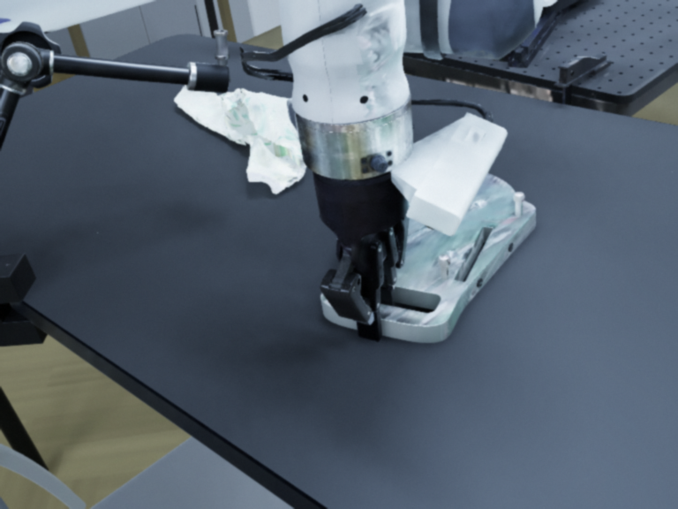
For the point at <173, 233> versus the point at <493, 383>, the deeper object is the point at <173, 233>.
Taking depth into account, the point at <288, 155> and the point at <46, 209> are 13 inches apart.
Comparing the point at <274, 172> with the point at <475, 473>, the object at greater depth is the point at <274, 172>.
